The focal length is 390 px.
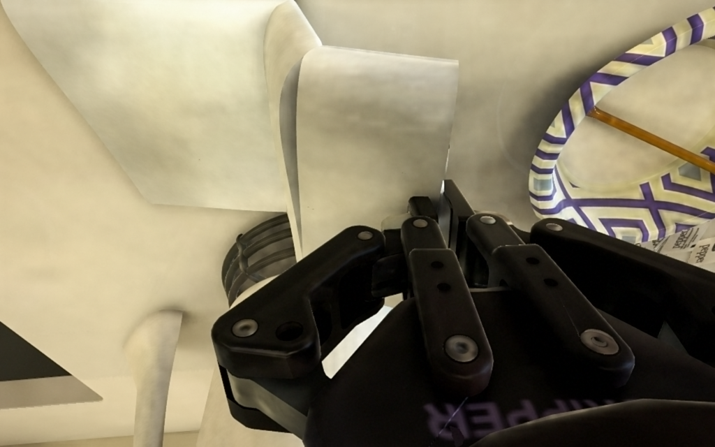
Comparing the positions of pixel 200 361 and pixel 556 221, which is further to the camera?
pixel 200 361

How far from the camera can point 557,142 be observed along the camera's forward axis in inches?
8.05

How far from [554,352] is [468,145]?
189 mm

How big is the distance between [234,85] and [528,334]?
17.7 centimetres

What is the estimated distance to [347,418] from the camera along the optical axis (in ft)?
0.224

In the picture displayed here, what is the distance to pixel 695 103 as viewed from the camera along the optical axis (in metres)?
0.233

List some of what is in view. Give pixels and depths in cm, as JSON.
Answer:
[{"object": "thin amber-brown stick", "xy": [678, 153], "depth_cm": 22.7}, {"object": "black wire towel holder", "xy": [244, 255], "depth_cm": 28.3}]

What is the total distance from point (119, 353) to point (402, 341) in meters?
0.428

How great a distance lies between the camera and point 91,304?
34.7 cm

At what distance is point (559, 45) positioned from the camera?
0.207m

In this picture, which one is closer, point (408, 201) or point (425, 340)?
point (425, 340)

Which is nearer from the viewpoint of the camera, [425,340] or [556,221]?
[425,340]

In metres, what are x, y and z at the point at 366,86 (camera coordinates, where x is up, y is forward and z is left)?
(0.045, 0.131, -0.003)

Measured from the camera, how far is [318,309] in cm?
10.9

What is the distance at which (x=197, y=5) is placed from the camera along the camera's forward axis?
0.179 meters

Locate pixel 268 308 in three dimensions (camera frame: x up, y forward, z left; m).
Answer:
(-0.019, 0.090, 0.020)

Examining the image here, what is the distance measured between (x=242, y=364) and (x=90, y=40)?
0.603 feet

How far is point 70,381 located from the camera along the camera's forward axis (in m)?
0.512
